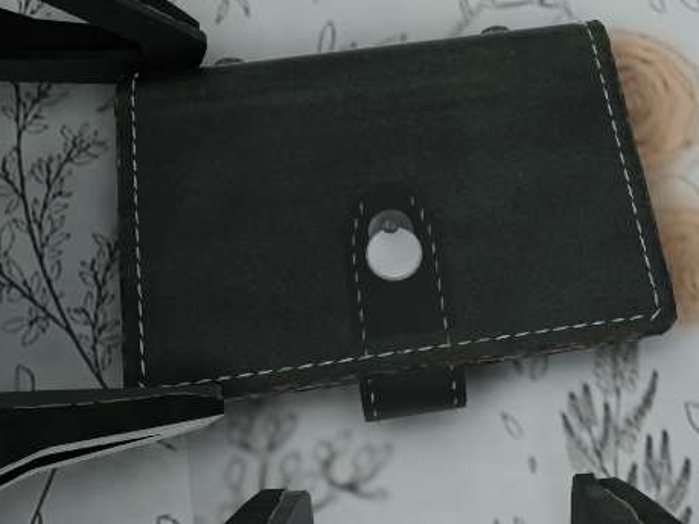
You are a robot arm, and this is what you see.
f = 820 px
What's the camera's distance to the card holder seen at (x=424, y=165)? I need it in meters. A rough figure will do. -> approx. 0.17 meters
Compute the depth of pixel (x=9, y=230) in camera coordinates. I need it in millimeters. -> approx. 191 millimeters
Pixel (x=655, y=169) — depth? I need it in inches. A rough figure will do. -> approx. 7 inches
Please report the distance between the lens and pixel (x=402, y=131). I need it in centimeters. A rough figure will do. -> approx. 17 centimeters
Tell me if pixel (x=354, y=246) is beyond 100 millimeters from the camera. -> yes
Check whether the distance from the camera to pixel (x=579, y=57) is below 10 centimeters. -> no
